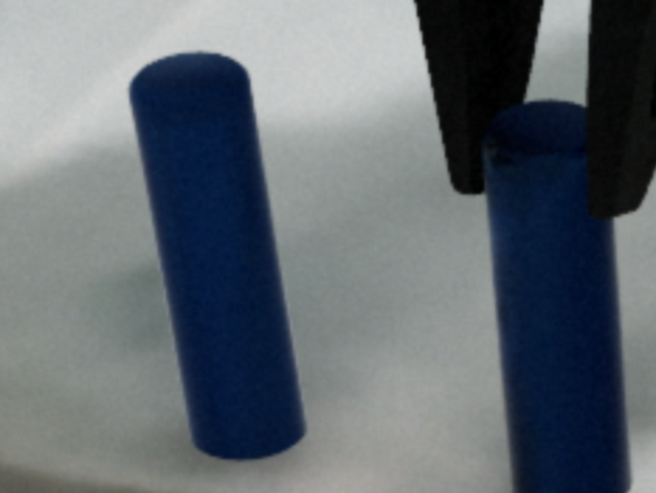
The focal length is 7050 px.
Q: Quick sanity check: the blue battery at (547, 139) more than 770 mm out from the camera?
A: yes
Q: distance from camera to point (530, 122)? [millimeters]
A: 1026 mm
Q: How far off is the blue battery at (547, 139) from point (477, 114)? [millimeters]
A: 11 mm
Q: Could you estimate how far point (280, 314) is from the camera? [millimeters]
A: 1072 mm
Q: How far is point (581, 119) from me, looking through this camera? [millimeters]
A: 1025 mm
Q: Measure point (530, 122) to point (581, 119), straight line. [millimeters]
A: 7 mm
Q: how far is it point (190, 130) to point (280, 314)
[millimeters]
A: 37 mm
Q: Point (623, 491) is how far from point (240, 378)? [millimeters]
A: 64 mm
